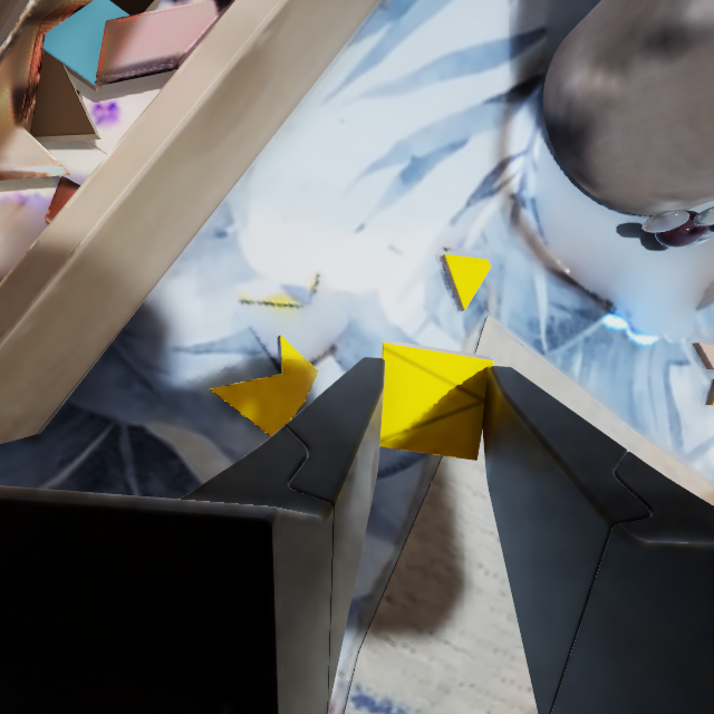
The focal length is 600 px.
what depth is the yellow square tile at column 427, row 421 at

roughly 113 millimetres

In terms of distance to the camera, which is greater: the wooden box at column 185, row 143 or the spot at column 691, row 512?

the wooden box at column 185, row 143

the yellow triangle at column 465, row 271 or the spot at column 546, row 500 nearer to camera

the spot at column 546, row 500

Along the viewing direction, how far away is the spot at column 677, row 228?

roughly 229 millimetres

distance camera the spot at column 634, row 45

roughly 185 millimetres

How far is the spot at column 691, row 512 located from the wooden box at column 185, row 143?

roughly 121 millimetres

